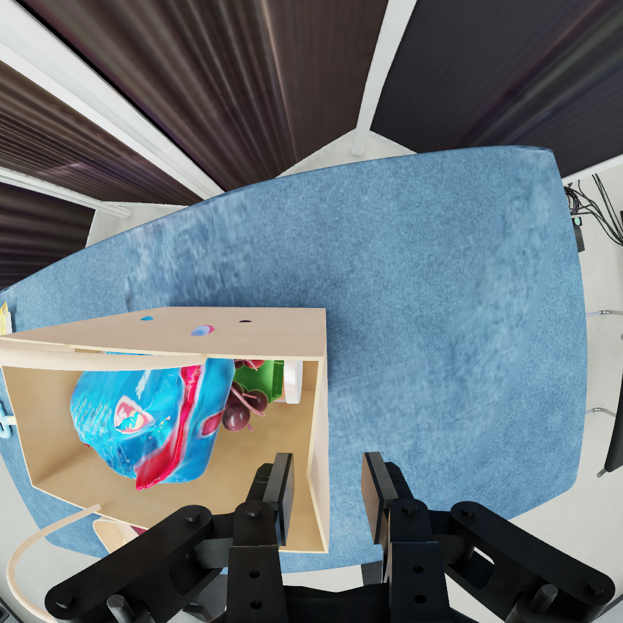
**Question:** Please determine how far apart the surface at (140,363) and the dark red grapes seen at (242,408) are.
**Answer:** Around 5.3 inches

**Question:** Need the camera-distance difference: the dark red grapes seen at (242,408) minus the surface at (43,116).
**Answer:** Around -2.9 inches

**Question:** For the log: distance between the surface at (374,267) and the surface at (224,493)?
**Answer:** Around 11.6 inches

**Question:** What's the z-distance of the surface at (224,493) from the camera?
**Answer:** Around 6.9 inches

